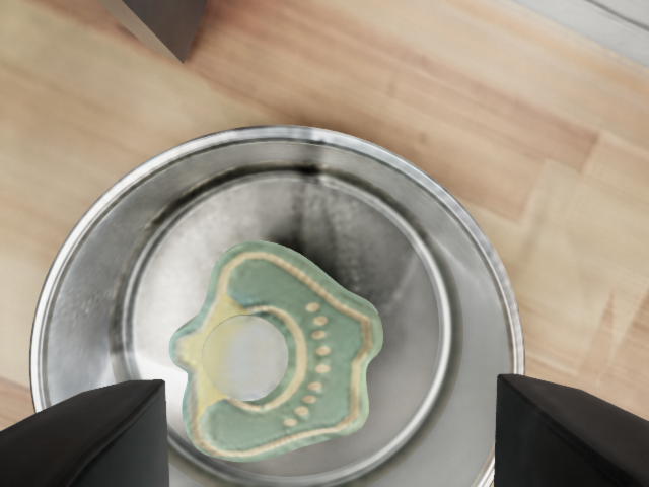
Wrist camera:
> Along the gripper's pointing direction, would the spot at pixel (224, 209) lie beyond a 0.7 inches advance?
Yes.
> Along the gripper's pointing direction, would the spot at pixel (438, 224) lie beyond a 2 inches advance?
No.
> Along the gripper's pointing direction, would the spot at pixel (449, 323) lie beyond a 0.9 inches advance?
Yes.
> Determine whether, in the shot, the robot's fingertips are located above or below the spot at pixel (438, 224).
Below.
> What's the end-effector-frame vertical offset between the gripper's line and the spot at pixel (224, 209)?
1.5 inches up.
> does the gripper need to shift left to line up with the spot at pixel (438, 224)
No.
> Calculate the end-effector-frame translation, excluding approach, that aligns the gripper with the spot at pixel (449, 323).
1.2 inches right, 0.4 inches up.
